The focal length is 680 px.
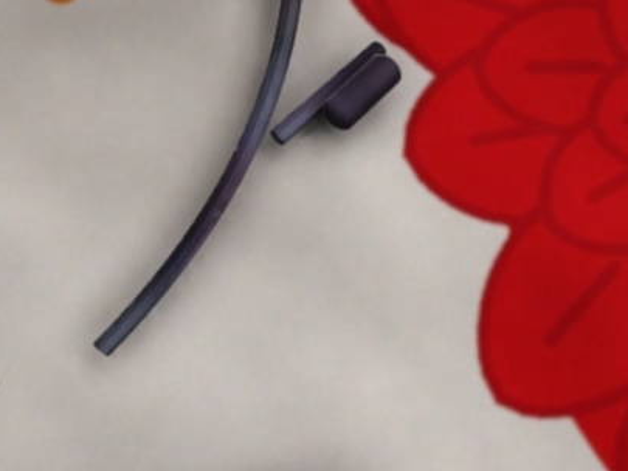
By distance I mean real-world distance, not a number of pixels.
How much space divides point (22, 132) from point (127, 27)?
0.033 meters

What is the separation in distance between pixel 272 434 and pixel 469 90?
0.089m

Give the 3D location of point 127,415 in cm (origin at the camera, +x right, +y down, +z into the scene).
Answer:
(-4.0, 3.9, 14.3)

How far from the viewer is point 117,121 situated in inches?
5.96

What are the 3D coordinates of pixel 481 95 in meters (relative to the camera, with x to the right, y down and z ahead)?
(0.038, -0.032, 0.159)

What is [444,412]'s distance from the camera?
14.8 cm

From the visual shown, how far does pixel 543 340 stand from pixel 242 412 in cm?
6.7

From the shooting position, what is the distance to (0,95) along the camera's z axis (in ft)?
0.496

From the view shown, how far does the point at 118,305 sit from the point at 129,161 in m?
0.032

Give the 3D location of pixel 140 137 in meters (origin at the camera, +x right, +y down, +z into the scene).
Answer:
(-0.038, -0.022, 0.151)

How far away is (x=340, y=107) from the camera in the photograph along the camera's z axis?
143 mm

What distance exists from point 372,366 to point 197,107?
69mm

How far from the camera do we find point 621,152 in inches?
6.23

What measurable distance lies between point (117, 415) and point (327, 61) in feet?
0.299

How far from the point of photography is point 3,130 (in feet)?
0.492

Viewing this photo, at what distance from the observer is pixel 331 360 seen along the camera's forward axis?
0.483ft

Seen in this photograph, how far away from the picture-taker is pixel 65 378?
0.471ft

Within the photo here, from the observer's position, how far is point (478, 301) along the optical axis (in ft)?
0.493
